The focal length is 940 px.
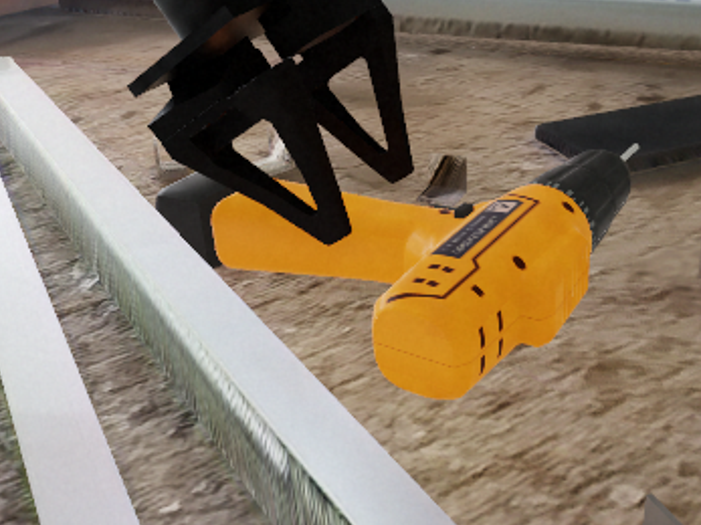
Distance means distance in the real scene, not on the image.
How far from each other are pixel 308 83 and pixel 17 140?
0.685 ft

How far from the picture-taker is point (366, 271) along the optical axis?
41.7cm

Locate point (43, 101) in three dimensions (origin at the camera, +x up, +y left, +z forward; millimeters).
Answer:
(95, 179, 567)

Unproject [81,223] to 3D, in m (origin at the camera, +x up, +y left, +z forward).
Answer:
(0.019, 0.127, 0.458)

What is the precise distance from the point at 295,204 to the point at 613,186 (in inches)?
6.07

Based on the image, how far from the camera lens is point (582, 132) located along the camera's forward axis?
571 millimetres

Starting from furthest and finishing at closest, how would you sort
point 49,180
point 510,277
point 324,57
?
point 49,180 → point 324,57 → point 510,277

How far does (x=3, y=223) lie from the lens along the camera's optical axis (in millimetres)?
420

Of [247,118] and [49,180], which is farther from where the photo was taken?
[49,180]

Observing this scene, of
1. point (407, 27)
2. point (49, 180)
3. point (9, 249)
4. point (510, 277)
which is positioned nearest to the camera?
point (510, 277)

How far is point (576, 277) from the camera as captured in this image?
37.9 centimetres

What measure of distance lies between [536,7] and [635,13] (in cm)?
8.0

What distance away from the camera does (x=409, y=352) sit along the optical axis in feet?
1.138

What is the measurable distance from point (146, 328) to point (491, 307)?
0.144 m

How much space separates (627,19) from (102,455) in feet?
1.905

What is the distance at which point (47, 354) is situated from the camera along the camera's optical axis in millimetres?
324

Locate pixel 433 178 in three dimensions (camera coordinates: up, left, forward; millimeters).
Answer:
(48, -47, 530)

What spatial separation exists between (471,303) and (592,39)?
0.466m

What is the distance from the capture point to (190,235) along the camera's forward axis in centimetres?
44.5

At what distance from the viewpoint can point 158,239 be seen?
1.297ft

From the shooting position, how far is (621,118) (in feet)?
1.940

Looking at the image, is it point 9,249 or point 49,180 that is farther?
point 49,180

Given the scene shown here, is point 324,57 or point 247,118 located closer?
point 247,118
